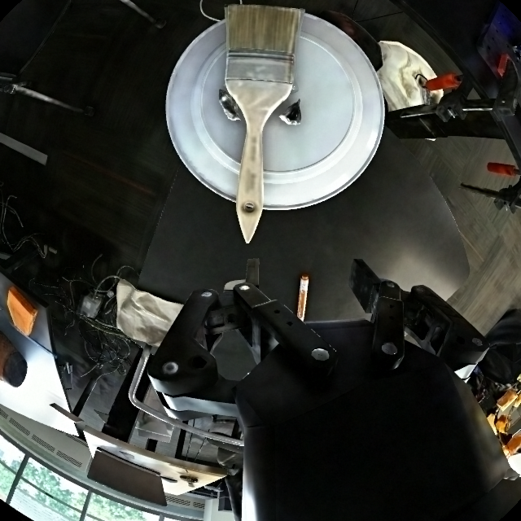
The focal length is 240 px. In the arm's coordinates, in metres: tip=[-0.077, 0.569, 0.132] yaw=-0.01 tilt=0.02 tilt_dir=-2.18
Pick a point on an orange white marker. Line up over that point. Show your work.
Orange white marker: at (303, 288)
Spot straight below the gripper: (285, 217)
Gap right in the picture ≈ 0.028 m
Gap up in the picture ≈ -0.096 m
Picture right, in the arm's axes = (cos(yaw), sin(yaw)) = (cos(-0.01), sin(-0.01)) = (1.000, -0.010)
Picture up, in the arm's axes = (-sin(yaw), cos(yaw)) = (0.010, 1.000)
Move = gap right × picture right + gap up × picture up = 0.028 × (1.000, -0.010) + (-0.096) × (0.010, 1.000) = (0.027, -0.096) m
Goal = tip + move = (-0.077, 0.569) + (0.027, -0.096) = (-0.050, 0.473) m
Distance to move = √(0.027² + (-0.096)²) = 0.100 m
Already lined up (within 0.02 m)? 0.100 ≥ 0.02, so no
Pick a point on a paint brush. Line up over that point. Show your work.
Paint brush: at (267, 50)
Spot straight below the gripper: (285, 217)
Gap right in the picture ≈ -0.027 m
Gap up in the picture ≈ 0.161 m
Picture right, in the arm's axes = (cos(yaw), sin(yaw)) = (cos(-0.01), sin(-0.01)) = (1.000, -0.010)
Picture up, in the arm's axes = (-sin(yaw), cos(yaw)) = (0.010, 1.000)
Move = gap right × picture right + gap up × picture up = -0.027 × (1.000, -0.010) + 0.161 × (0.010, 1.000) = (-0.025, 0.161) m
Goal = tip + move = (-0.077, 0.569) + (-0.025, 0.161) = (-0.102, 0.730) m
Distance to move = √((-0.025)² + 0.161²) = 0.163 m
Already lined up (within 0.02 m)? 0.163 ≥ 0.02, so no
